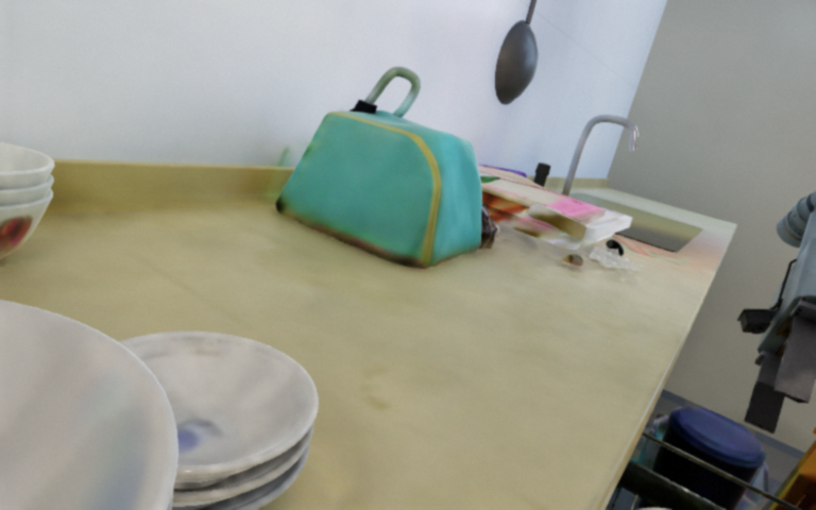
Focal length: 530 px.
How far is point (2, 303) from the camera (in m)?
0.151
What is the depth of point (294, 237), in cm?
66.4
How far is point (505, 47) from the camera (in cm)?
129.5
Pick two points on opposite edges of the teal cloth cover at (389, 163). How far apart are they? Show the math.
Real size ≈ 25.5 cm
Edges: (317, 128), (481, 209)
Size in the image = √((481 − 317)² + (209 − 128)²) = 183 px
